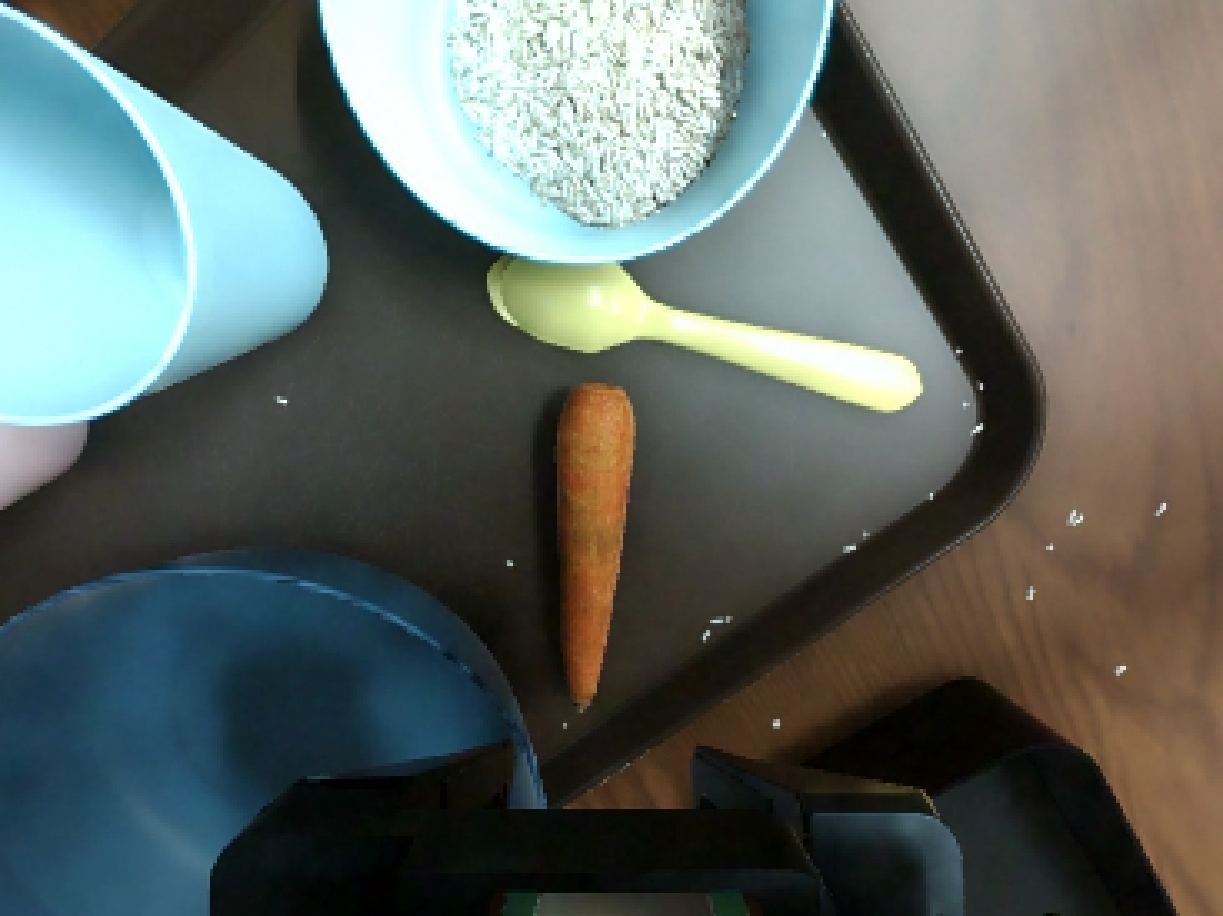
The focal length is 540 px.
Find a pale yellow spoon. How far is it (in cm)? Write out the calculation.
Location: (594, 324)
Opposite edges: (486, 285), (915, 370)
Apparent size = √((915 - 486)² + (370 - 285)²) = 437 px
Real size ≈ 15.7 cm
Distance = focal length × real size / apparent size = 540 × 15.7 / 437 = 19.4 cm
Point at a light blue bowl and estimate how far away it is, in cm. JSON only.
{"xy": [421, 121], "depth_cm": 15.8}
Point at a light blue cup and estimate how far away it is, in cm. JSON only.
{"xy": [4, 214], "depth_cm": 13.3}
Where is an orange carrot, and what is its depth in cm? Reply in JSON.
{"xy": [591, 467], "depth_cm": 17.7}
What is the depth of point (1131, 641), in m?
0.243
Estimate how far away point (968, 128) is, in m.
0.182
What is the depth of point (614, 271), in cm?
18.1
